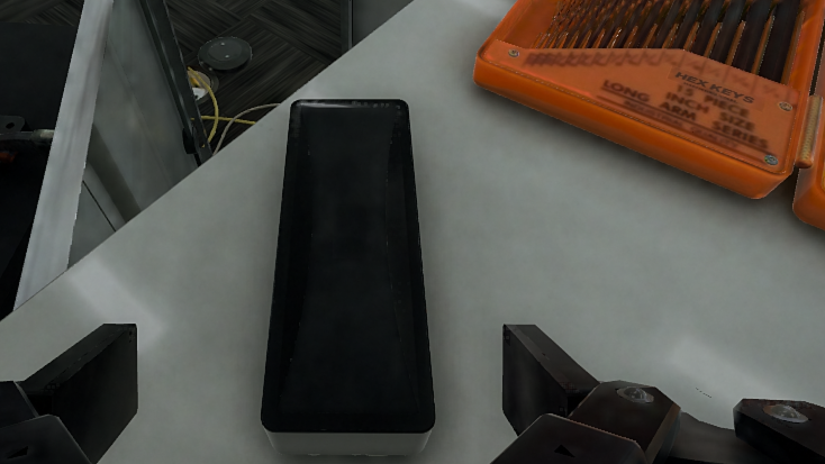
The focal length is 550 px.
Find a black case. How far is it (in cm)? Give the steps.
Pixel: (341, 185)
Opposite edges: (348, 99), (348, 454)
Apparent size = 454 - 99 = 355 px
Physical size ~ 12.3 cm
Depth = focal length * physical size / apparent size = 550 * 12.3 / 355 = 19.1 cm
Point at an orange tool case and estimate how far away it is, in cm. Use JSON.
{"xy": [700, 53], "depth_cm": 25.7}
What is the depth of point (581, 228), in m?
0.216
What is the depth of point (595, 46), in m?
0.260
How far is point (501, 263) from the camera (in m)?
0.207
